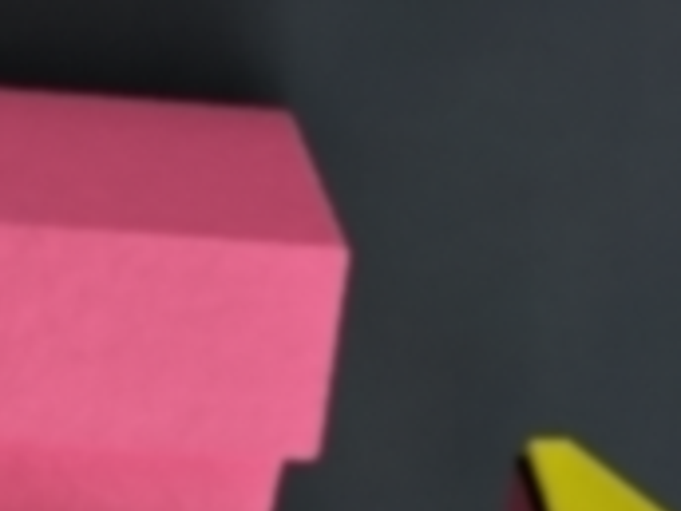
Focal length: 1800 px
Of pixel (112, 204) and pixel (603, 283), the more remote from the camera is pixel (603, 283).
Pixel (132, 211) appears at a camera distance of 15.0 cm.
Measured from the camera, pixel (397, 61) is 18.4 cm away.
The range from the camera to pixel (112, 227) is 14.5 cm.
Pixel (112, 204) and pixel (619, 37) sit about 6.1 cm from each other.
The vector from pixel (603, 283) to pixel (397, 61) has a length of 3.4 cm.
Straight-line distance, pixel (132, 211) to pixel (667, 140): 6.6 cm.
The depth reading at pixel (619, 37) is 18.7 cm.
